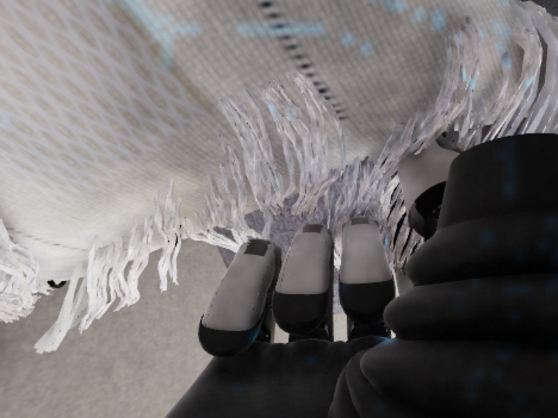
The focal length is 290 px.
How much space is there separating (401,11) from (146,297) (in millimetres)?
548

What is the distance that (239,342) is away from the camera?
64 mm

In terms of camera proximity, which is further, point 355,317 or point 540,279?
point 355,317

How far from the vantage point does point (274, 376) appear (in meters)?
0.06

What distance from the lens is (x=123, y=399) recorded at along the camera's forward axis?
1.540ft

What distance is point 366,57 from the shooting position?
55 mm

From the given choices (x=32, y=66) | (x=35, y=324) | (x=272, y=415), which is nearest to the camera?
(x=272, y=415)

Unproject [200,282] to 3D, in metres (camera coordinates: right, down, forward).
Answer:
(-0.127, 0.138, 0.565)

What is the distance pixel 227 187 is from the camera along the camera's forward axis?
0.07 m

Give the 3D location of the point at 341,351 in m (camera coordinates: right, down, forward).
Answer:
(0.017, 0.038, 0.071)

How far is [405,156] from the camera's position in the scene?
6.6cm

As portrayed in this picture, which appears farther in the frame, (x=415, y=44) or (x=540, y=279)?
(x=415, y=44)

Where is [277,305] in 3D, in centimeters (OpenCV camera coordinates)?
(0.1, 2.1, 6.2)

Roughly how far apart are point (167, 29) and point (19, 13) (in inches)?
0.91

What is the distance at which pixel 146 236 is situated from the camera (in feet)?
0.30

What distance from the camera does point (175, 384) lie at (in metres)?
0.50

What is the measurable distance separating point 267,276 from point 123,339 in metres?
0.50

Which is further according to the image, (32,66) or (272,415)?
(32,66)

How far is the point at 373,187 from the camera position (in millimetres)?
79

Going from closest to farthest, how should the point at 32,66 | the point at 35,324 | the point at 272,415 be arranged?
the point at 272,415 → the point at 32,66 → the point at 35,324

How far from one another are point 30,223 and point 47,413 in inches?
18.83

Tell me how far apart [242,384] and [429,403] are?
4.5cm

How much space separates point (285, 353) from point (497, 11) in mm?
91
